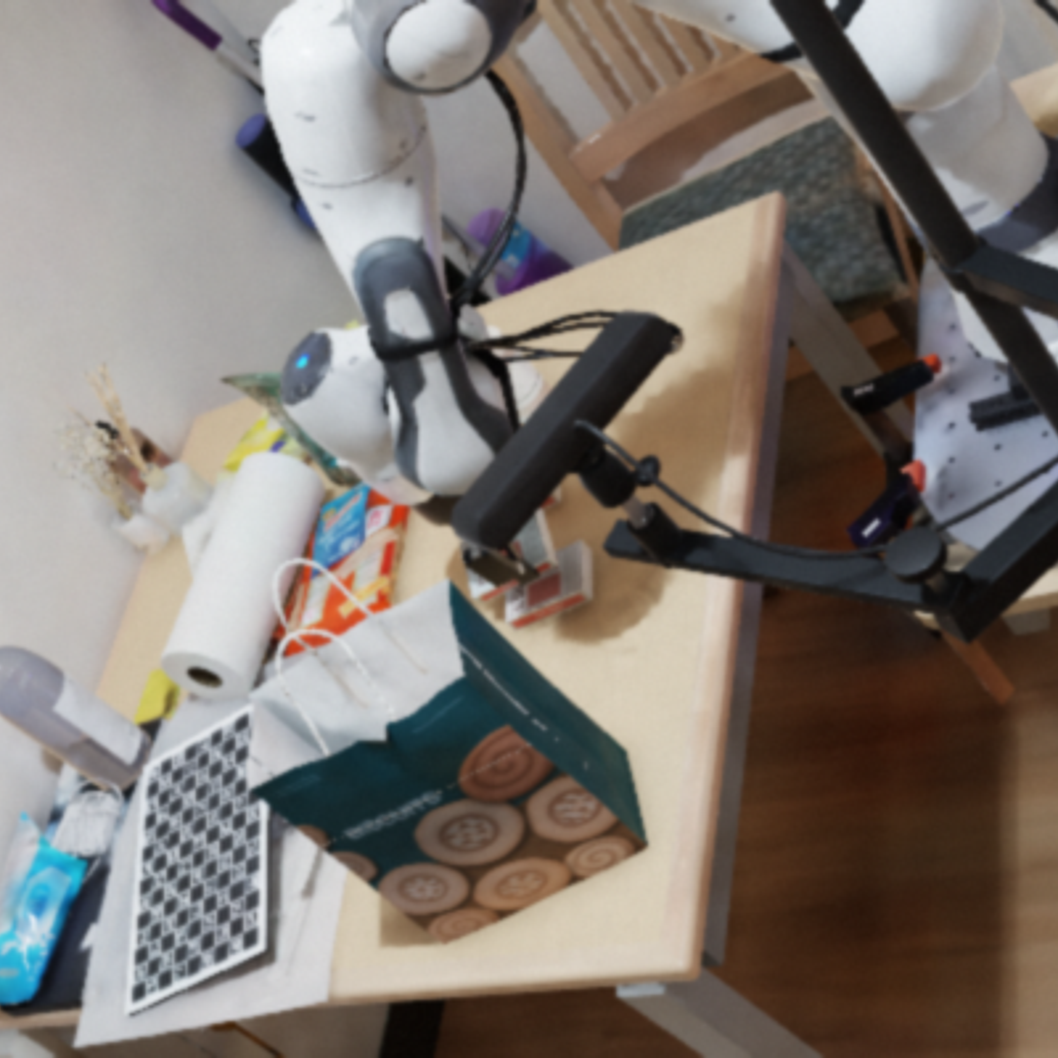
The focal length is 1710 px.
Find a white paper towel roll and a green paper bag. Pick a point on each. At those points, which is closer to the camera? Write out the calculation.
White paper towel roll: pixel (273, 530), depth ≈ 194.9 cm
Green paper bag: pixel (458, 800), depth ≈ 137.0 cm
Compare the depths: 137.0 < 194.9
Closer to the camera: green paper bag
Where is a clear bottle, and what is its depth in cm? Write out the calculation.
Location: (54, 707)
Opposite edges: (42, 747), (84, 687)
Apparent size = √((84 - 42)² + (747 - 687)²) = 73 px
Physical size ≈ 8.0 cm
Distance = focal length × physical size / apparent size = 1710 × 8.0 / 73 = 187.4 cm
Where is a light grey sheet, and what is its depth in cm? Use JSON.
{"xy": [265, 982], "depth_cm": 163.0}
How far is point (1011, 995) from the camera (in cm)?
197.6
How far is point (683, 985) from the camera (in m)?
1.39
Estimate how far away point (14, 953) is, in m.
1.83
